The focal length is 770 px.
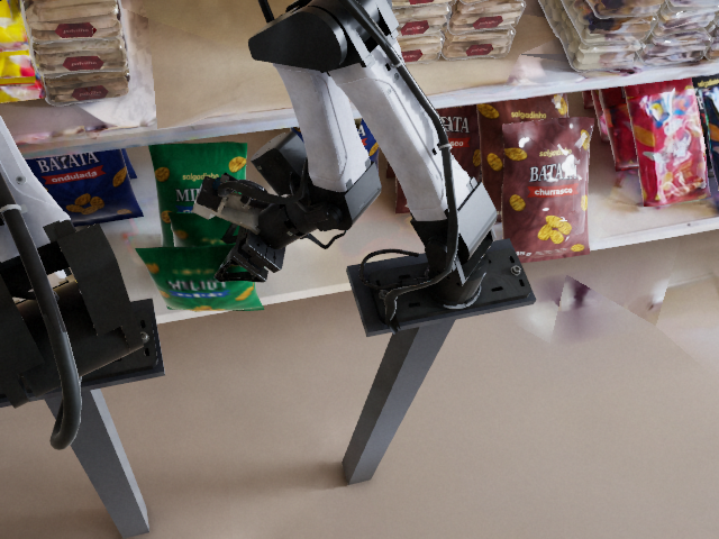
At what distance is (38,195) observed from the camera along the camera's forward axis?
461mm

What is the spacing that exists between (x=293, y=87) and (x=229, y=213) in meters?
0.245

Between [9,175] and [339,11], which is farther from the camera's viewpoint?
[339,11]

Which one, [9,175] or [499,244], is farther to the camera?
[499,244]

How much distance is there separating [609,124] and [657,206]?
21.4cm

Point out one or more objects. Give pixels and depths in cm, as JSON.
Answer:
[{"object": "brown snack bag", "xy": [547, 162], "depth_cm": 136.3}, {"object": "red snack bag", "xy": [681, 177], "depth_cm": 152.2}, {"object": "green snack bag", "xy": [193, 276], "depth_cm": 108.6}, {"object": "clear food pack", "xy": [612, 27], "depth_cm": 112.6}]

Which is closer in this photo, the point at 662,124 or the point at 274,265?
the point at 274,265

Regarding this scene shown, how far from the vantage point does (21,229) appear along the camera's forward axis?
438mm

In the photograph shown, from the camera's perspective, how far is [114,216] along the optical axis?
4.502 ft

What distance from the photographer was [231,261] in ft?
3.385

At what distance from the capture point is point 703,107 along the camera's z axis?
1465 millimetres

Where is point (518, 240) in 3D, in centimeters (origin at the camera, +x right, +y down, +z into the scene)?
(29.2, -5.3, 141.5)

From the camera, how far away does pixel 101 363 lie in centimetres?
51.9

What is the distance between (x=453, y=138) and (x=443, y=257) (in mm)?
594

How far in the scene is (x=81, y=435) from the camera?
100.2cm

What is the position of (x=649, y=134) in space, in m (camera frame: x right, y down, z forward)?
(0.545, -0.254, 1.447)

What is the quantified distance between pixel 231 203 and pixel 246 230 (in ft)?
0.135

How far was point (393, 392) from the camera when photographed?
1.192 m
